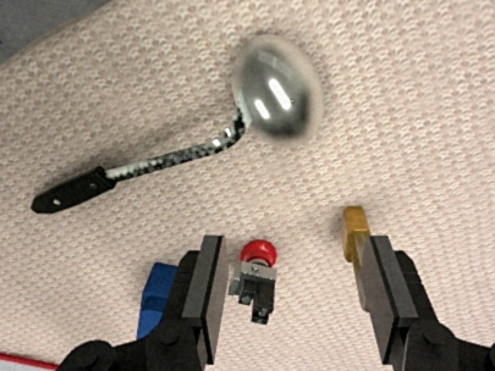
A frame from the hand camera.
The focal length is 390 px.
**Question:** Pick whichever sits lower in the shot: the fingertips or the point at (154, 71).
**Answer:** the fingertips

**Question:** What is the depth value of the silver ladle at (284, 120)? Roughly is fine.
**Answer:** 10 inches

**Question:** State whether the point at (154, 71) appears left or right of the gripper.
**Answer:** left

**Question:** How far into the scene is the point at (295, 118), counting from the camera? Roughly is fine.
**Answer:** 10 inches

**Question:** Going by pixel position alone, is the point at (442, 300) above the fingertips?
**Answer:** no

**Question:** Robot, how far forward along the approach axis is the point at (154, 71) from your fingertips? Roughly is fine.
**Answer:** 6 inches

